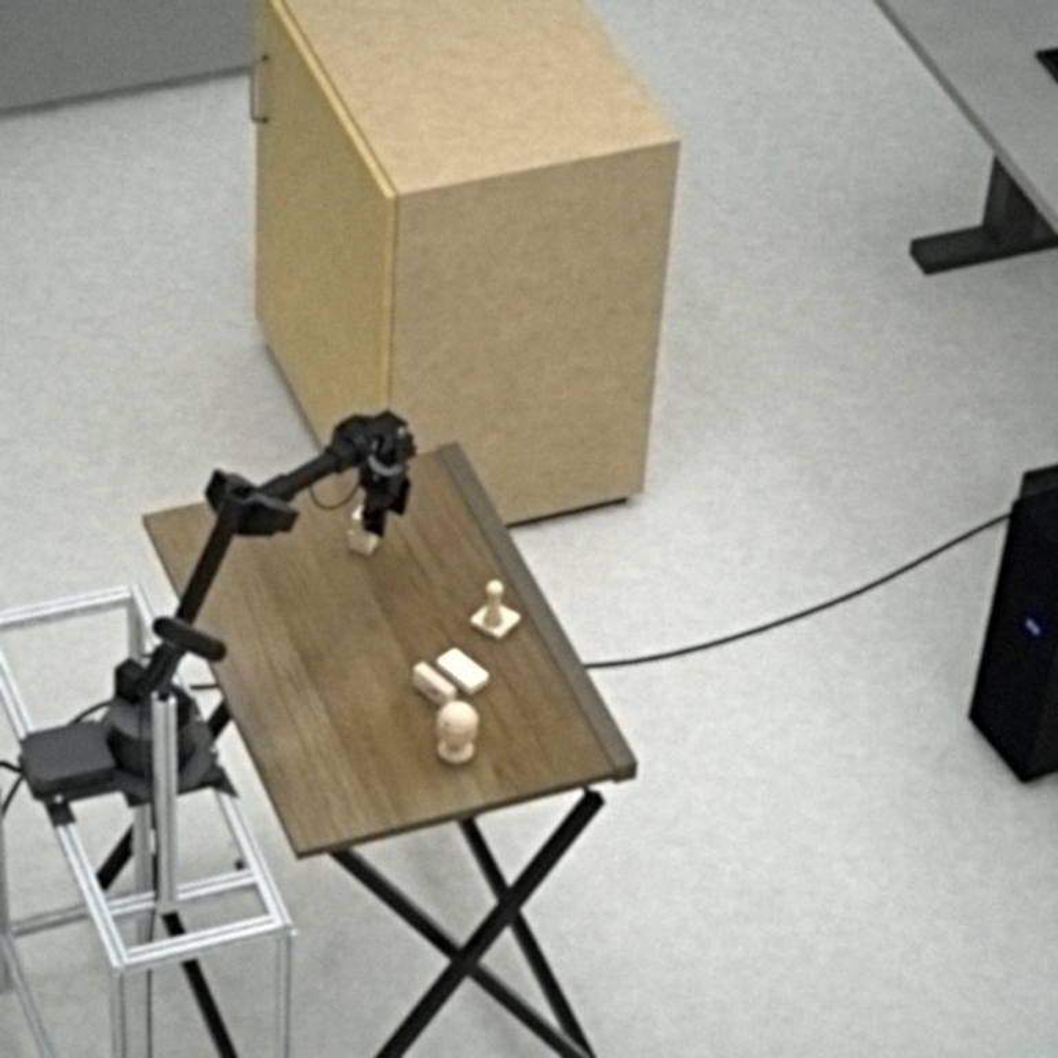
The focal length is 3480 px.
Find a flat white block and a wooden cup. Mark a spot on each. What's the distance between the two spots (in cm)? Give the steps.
Flat white block: pixel (458, 666), depth ≈ 433.3 cm
Wooden cup: pixel (453, 743), depth ≈ 420.2 cm
Difference across the image ≈ 8.8 cm
Depth difference = 433.3 - 420.2 = 13.1 cm
Total distance = sqrt(difference across the image^2 + depth difference^2) = sqrt(8.8^2 + 13.1^2) = 15.8 cm
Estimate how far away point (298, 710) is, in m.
4.283
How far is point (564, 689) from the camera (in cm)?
433.5
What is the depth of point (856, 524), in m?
5.663
